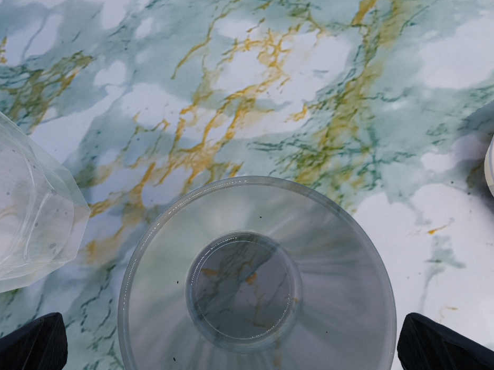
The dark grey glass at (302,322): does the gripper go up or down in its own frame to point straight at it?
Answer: To aim directly at the dark grey glass at (302,322), the end effector must shift, in its own frame, down.
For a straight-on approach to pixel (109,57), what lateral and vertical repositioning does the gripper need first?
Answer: The gripper is lined up with pixel (109,57) once it moves 73 mm left and 75 mm up.
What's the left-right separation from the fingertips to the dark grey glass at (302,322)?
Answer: The lateral offset of the dark grey glass at (302,322) from the gripper fingertips is 31 mm right.
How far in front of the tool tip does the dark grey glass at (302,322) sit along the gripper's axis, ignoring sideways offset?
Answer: In the pointing direction, the distance still to close between the jaws and the dark grey glass at (302,322) is 44 mm.
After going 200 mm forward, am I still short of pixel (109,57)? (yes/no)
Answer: No
